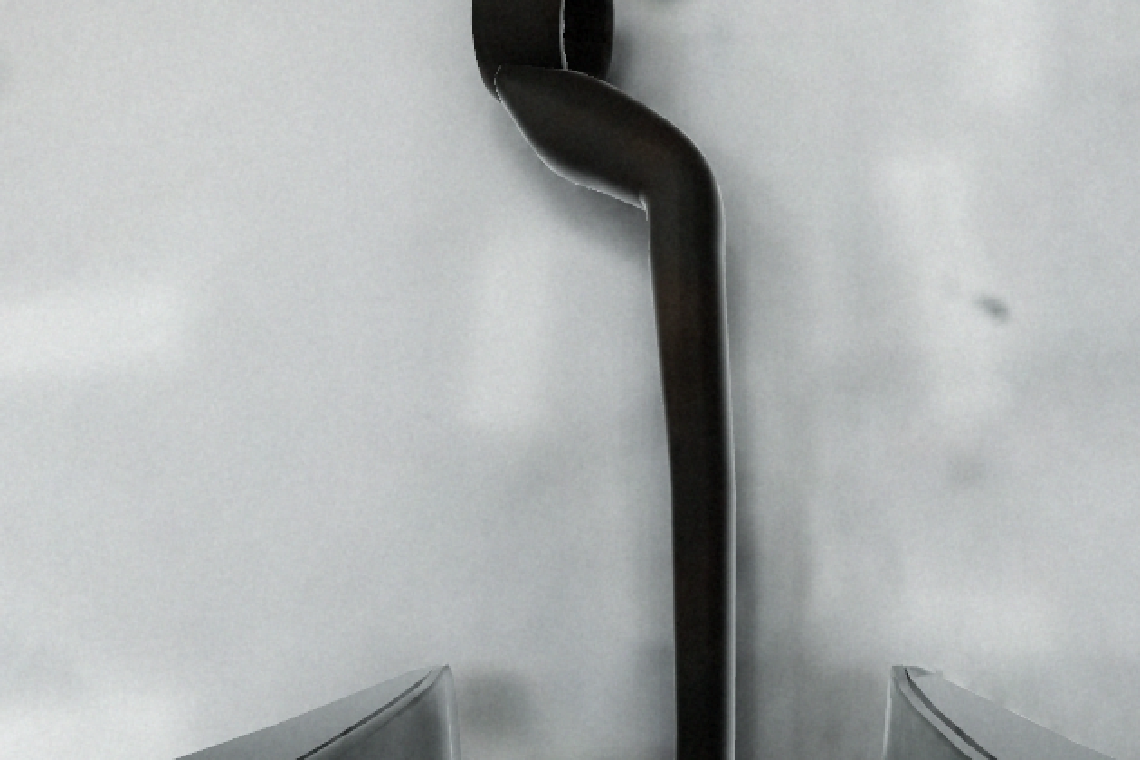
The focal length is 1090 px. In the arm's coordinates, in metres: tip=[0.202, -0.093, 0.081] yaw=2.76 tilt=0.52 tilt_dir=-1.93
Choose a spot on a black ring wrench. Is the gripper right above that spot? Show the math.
Black ring wrench: at (543, 73)
Spot straight below the gripper: (672, 718)
Offset right in the image ≈ -0.014 m
Offset up in the image ≈ 0.070 m
Image right, in the arm's axes = (cos(yaw), sin(yaw)) = (cos(2.76), sin(2.76)) = (-0.928, 0.372)
Image up, in the arm's axes = (-sin(yaw), cos(yaw)) = (-0.372, -0.928)
Move = offset right × image right + offset up × image up = -0.014 × (-0.928, 0.372) + 0.070 × (-0.372, -0.928) = (-0.013, -0.070) m
Target = tip + move = (0.202, -0.093) + (-0.013, -0.070) = (0.189, -0.163) m
Length of the move = √((-0.013)² + (-0.070)²) = 0.071 m
Lined up (within 0.02 m)? 0.071 ≥ 0.02, so no
